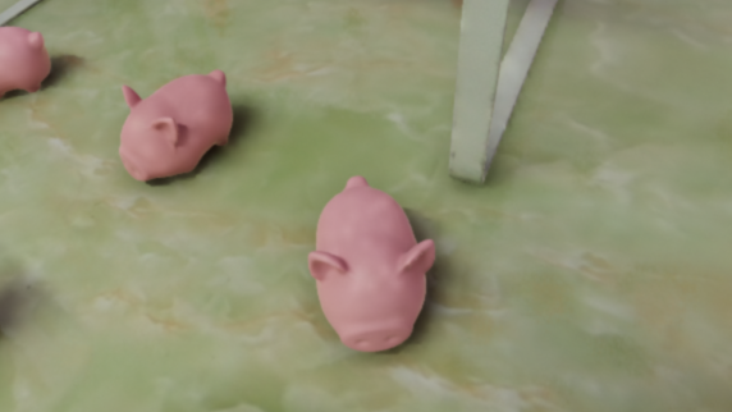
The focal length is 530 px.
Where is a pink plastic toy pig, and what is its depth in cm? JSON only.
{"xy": [388, 300], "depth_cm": 13.4}
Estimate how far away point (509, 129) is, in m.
0.201
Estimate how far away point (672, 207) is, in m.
0.169
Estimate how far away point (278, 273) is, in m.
0.169
